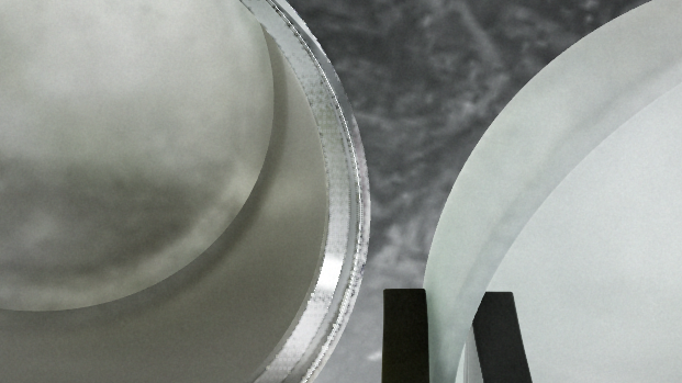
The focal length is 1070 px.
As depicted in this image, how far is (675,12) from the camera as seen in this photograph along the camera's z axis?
5.74 inches

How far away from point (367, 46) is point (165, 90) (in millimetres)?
67

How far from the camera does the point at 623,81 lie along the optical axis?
0.136 m

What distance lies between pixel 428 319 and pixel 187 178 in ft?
0.706

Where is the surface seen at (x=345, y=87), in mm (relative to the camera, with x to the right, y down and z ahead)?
(2, -35, 361)

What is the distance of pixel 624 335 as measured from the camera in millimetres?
212

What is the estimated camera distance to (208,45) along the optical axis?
1.127 feet

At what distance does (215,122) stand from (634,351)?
7.17 inches

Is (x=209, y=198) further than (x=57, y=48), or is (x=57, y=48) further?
(x=209, y=198)

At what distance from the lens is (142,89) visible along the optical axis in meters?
0.346

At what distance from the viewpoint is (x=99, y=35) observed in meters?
0.336

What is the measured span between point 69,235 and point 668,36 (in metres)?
0.264

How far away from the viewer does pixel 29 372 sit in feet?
1.123

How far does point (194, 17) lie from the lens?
0.339 m

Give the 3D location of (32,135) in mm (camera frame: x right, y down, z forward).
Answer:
(-98, -18, 347)

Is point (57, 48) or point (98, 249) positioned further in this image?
point (98, 249)

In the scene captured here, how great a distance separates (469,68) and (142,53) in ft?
0.357

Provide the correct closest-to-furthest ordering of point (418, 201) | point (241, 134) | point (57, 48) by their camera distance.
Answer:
1. point (57, 48)
2. point (241, 134)
3. point (418, 201)

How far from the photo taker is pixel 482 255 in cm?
13.9

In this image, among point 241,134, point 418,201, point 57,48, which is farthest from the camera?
point 418,201

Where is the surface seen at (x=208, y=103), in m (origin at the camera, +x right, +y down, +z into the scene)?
(-0.043, -0.029, 0.352)

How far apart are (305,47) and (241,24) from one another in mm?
97
